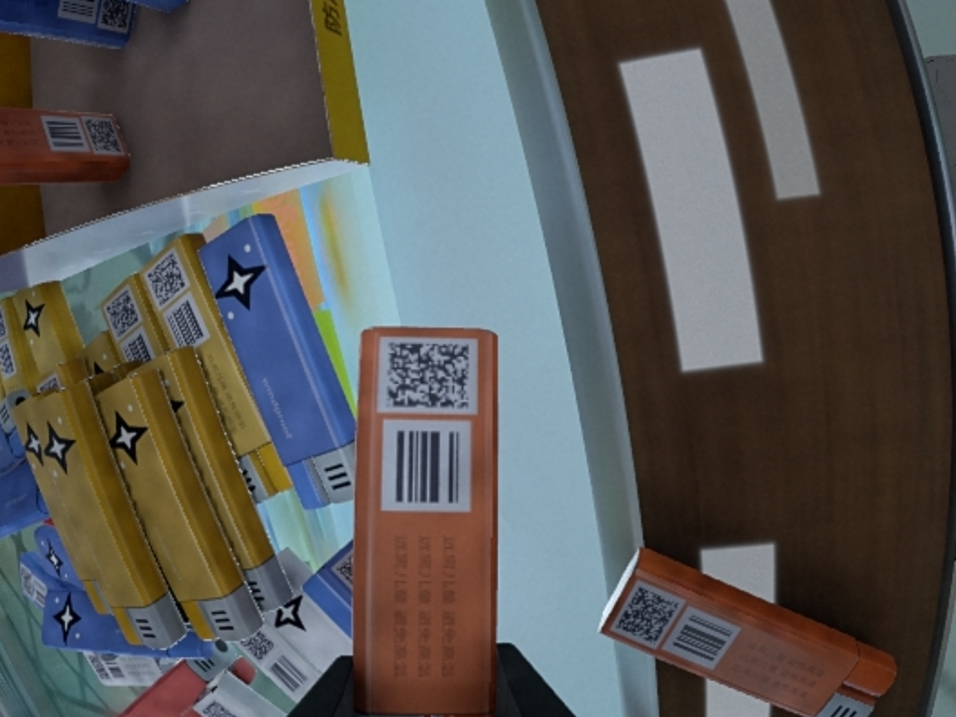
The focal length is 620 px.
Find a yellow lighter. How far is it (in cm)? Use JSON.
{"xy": [196, 569], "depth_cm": 16.2}
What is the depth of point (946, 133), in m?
0.567
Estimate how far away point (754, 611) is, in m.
0.135
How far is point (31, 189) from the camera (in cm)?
18.7
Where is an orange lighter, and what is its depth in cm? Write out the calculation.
Position in the image: (444, 393)
Edges: (353, 558), (497, 558)
Apparent size = 497 − 353 = 144 px
True size ≈ 2.4 cm
Depth = focal length × true size / apparent size = 620 × 2.4 / 144 = 10.3 cm
